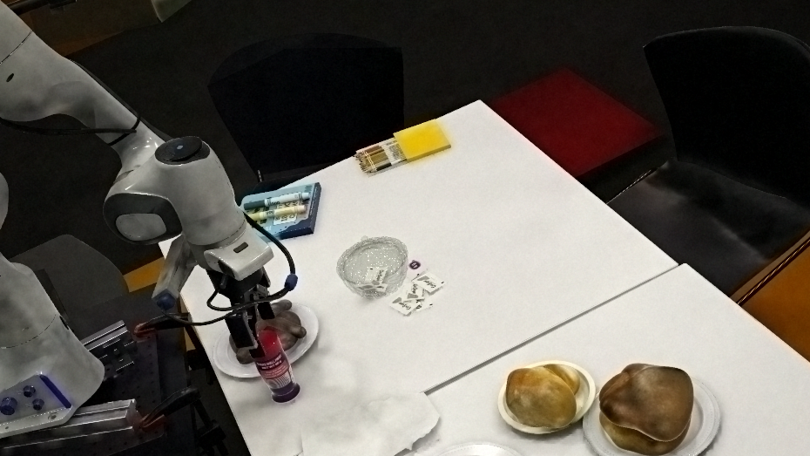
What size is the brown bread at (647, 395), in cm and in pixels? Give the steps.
Physical span ≈ 12.2 cm
Edge pixels: (608, 381), (691, 412)
Apparent span = √((691 − 608)² + (412 − 381)²) = 89 px
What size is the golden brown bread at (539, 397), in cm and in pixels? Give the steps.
Physical span ≈ 9.8 cm
Edge pixels: (505, 397), (574, 397)
Apparent span = 574 − 505 = 69 px
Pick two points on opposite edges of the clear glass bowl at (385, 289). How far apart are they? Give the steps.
Physical span ≈ 10.2 cm
Edge pixels: (351, 292), (406, 273)
Apparent span = √((406 − 351)² + (292 − 273)²) = 58 px
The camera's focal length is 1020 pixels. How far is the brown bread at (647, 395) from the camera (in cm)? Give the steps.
Depth = focal length × physical span / apparent span = 1020 × 12.2 / 89 = 139.8 cm
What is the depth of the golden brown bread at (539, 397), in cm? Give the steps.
Depth = focal length × physical span / apparent span = 1020 × 9.8 / 69 = 144.9 cm
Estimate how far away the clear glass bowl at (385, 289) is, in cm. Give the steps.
Depth = focal length × physical span / apparent span = 1020 × 10.2 / 58 = 179.4 cm
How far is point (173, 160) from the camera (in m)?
1.33
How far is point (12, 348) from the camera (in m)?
1.55
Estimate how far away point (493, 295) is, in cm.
172.2
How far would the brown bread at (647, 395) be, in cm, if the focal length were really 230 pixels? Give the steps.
Depth = focal length × physical span / apparent span = 230 × 12.2 / 89 = 31.5 cm
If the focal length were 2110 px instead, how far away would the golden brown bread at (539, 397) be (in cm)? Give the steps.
Depth = focal length × physical span / apparent span = 2110 × 9.8 / 69 = 299.7 cm
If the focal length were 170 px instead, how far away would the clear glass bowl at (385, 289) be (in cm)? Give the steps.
Depth = focal length × physical span / apparent span = 170 × 10.2 / 58 = 29.9 cm
